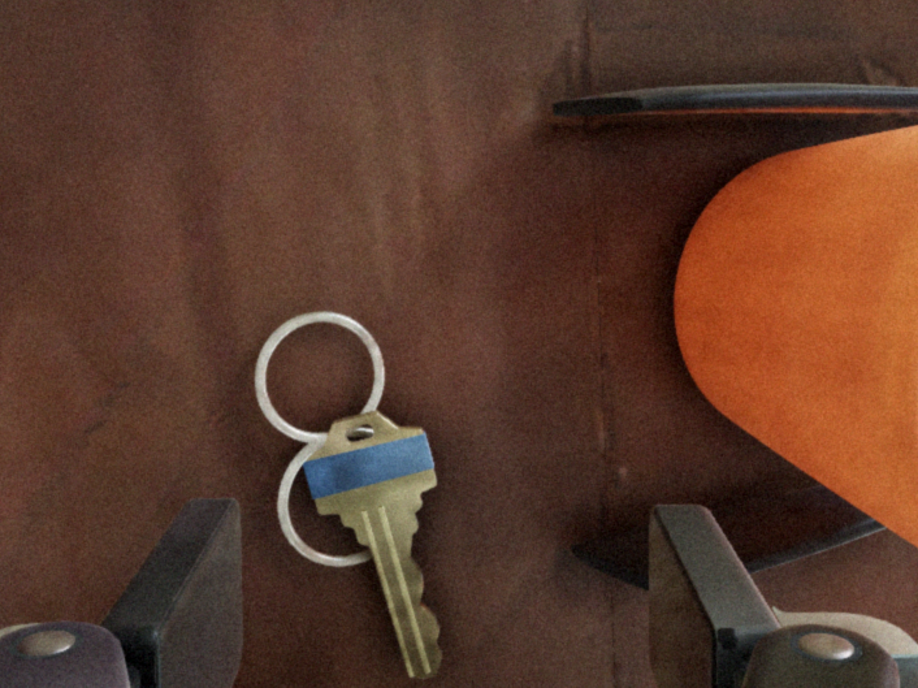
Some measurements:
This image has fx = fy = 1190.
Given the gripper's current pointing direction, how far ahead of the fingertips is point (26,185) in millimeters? Something like 53mm.
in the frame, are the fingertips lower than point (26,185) Yep.
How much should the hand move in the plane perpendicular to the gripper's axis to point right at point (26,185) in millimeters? 69mm left and 43mm up, roughly.
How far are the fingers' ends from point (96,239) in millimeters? Around 89mm, I'd say.
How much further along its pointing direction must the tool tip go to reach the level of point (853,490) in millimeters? Looks like 34mm.
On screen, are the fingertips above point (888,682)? Yep.
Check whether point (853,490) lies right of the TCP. Yep
